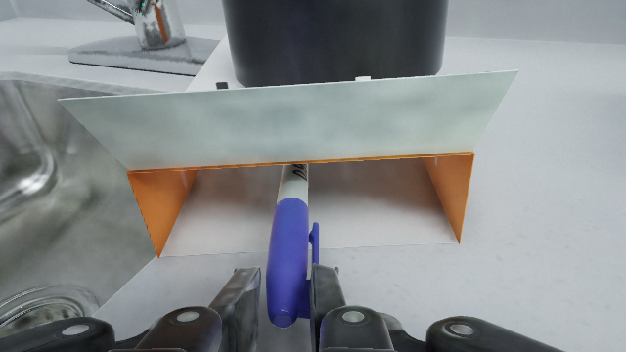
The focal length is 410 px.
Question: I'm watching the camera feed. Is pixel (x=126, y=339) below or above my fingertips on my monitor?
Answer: Below

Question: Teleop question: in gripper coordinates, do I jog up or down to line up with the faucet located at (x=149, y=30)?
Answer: Up

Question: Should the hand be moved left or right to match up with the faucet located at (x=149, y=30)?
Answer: Left

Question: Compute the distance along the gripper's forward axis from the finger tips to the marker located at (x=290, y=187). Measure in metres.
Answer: 0.033 m

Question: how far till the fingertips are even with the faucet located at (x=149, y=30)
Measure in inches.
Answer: 10.1 in

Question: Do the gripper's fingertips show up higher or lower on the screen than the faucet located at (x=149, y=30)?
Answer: Lower

